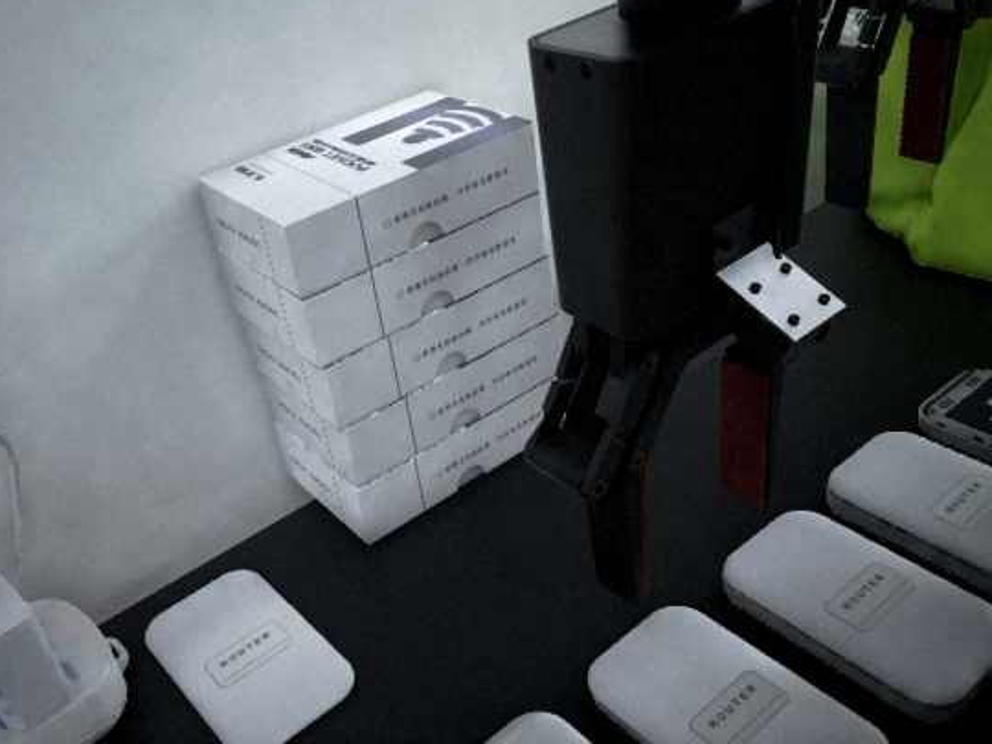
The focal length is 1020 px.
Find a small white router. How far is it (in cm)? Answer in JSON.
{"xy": [258, 653], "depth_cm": 47.4}
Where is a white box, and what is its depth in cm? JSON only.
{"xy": [381, 434], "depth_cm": 50.6}
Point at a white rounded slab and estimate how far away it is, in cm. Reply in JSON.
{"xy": [961, 507], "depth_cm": 46.8}
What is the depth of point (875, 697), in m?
0.413
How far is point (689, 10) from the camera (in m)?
0.296
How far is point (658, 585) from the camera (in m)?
0.480
